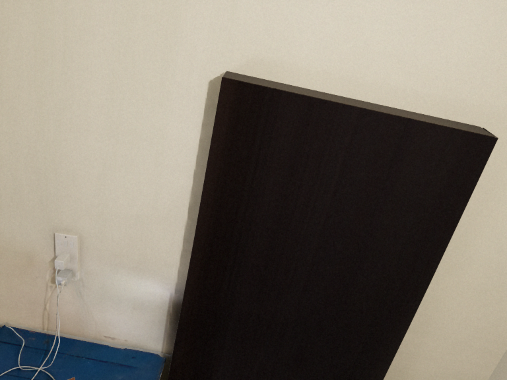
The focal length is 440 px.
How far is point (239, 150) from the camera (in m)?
1.405
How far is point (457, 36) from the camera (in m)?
1.333
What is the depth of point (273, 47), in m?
1.373
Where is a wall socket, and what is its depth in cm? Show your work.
Pixel: (69, 262)
Edge pixels: (55, 255), (79, 255)
Apparent size = 79 - 55 = 24 px
Physical size ≈ 9.5 cm
Distance = focal length × physical size / apparent size = 440 × 9.5 / 24 = 174.2 cm
